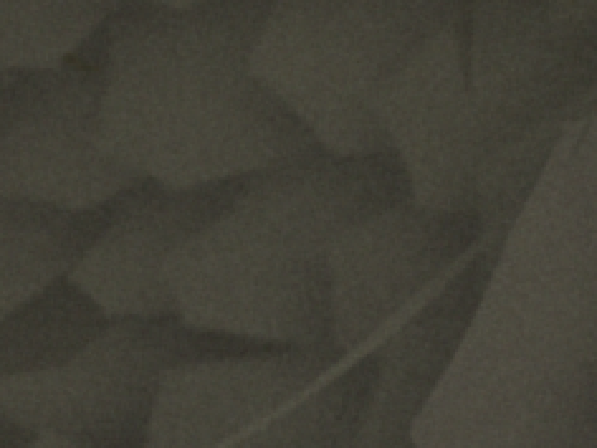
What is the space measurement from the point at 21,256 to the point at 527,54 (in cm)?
1.9

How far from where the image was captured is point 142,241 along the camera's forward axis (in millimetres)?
43

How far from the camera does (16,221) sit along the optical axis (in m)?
0.046

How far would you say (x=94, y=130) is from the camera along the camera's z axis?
1.78 inches

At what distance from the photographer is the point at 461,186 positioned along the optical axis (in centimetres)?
3.5

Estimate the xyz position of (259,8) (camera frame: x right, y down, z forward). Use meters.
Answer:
(-0.001, -0.007, 0.045)

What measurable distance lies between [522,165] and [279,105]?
1.3 cm

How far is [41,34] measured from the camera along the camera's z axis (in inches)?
1.76

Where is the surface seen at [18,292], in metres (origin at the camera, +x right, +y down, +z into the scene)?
(-0.009, 0.002, 0.043)

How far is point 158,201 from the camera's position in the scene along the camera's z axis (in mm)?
45

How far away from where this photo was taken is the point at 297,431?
3.7cm

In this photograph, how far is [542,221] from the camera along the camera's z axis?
0.018 metres

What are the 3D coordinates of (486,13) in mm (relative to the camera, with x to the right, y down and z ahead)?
(6, -6, 38)

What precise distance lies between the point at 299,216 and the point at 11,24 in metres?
0.012

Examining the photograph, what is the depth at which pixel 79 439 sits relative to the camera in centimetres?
4.0

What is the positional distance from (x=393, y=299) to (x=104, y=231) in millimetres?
14
